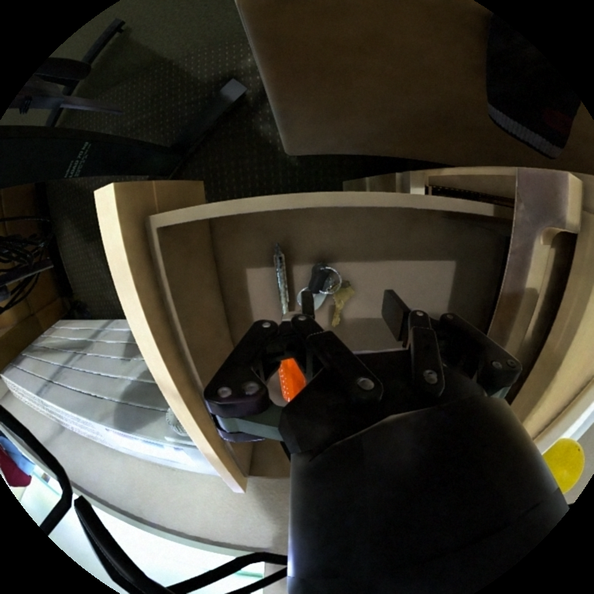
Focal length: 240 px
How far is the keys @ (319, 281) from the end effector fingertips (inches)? I'd put it at 2.3 inches.
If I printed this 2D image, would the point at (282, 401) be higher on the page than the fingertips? No.
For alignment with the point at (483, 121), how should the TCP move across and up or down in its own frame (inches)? It's 7.5 inches right and 7.8 inches up in the gripper's frame.
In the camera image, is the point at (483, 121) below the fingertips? No.
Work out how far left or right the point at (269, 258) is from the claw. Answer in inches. About 2.5 inches left, I think.
